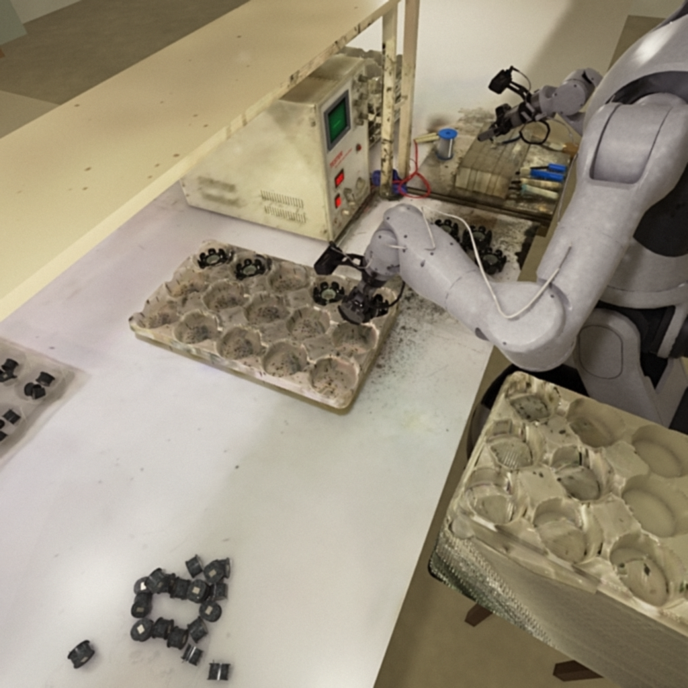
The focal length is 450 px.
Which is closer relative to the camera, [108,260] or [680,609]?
[680,609]

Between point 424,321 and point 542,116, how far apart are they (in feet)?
1.90

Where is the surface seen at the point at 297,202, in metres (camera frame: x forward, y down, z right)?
(1.287, -0.402, -0.131)

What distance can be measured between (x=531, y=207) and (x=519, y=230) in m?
0.11

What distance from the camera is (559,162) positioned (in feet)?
5.05

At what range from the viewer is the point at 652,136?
0.57m

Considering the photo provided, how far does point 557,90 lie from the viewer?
3.536 ft

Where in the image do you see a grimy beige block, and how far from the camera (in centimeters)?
(500, 164), 142.9 centimeters

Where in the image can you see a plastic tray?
[288,351]

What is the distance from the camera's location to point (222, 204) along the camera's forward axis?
56.76 inches

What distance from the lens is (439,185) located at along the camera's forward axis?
1.52 m

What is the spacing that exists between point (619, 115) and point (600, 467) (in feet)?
1.93

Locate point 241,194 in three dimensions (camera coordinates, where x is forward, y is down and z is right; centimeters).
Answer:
(136.8, -45.1, -30.9)

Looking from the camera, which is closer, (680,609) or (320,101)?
(680,609)

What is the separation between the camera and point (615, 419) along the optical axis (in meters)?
0.89

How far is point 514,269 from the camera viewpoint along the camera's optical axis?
1.25 m

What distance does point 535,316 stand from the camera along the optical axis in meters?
0.58

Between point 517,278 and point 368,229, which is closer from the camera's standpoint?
point 517,278

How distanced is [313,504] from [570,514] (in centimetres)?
46.2
